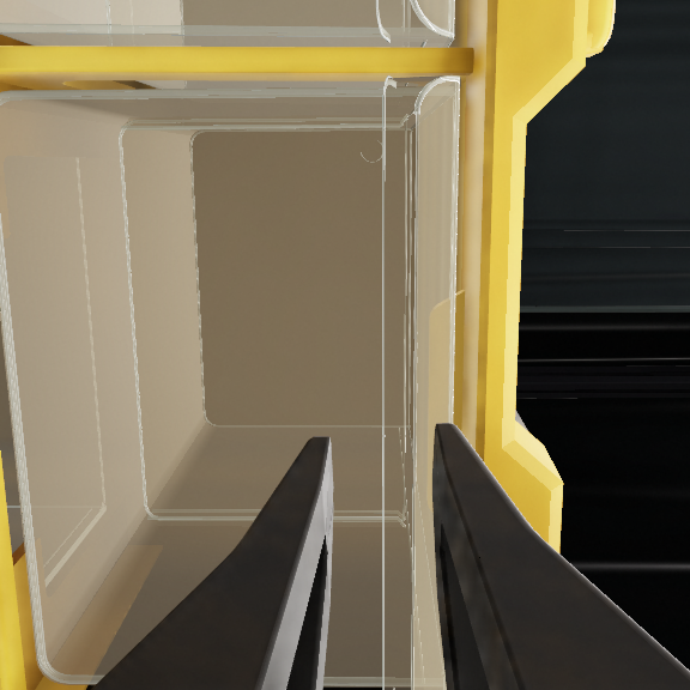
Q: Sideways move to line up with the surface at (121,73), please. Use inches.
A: 1.7 in left
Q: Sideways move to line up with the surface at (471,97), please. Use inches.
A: 0.6 in right
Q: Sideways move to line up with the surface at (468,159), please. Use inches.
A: 0.6 in right
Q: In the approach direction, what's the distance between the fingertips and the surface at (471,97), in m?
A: 0.034 m
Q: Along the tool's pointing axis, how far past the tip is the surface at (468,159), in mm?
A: 31 mm
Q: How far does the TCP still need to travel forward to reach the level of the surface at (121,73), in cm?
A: 3.6 cm
